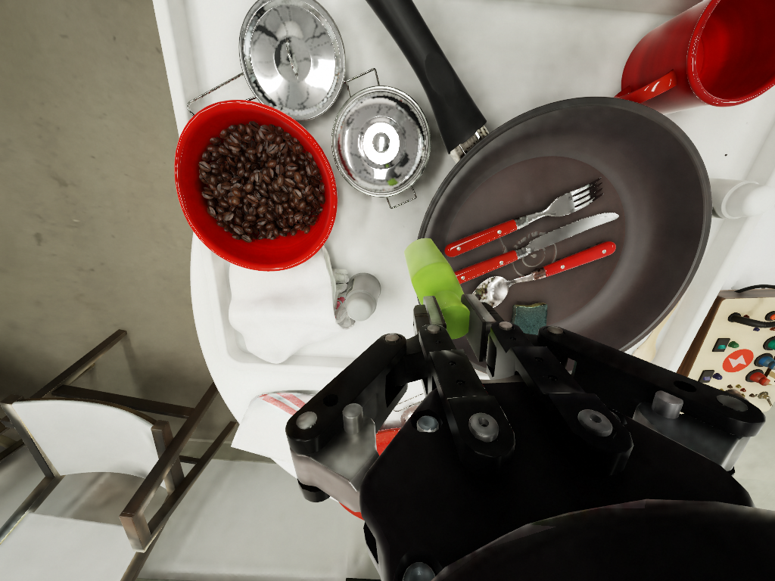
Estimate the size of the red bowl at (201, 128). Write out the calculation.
Physical size ≈ 16.1 cm
Edges: (255, 102), (255, 270)
Size in pixels = 270 - 102 = 168 px
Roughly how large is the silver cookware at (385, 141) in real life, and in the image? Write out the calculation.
Physical size ≈ 9.5 cm
Edges: (333, 141), (429, 141)
Size in pixels = 429 - 333 = 96 px
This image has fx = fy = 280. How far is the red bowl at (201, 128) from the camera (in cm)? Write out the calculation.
Distance = focal length × physical size / size in pixels = 280 × 16.1 / 168 = 26.8 cm
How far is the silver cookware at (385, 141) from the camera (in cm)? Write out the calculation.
Distance = focal length × physical size / size in pixels = 280 × 9.5 / 96 = 27.7 cm
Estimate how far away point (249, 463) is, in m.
1.418
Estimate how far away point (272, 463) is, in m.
1.422
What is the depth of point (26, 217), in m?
1.065
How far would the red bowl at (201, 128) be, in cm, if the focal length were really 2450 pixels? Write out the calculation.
Distance = focal length × physical size / size in pixels = 2450 × 16.1 / 168 = 234.8 cm
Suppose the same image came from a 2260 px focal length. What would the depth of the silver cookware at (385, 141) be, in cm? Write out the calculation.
Distance = focal length × physical size / size in pixels = 2260 × 9.5 / 96 = 223.6 cm
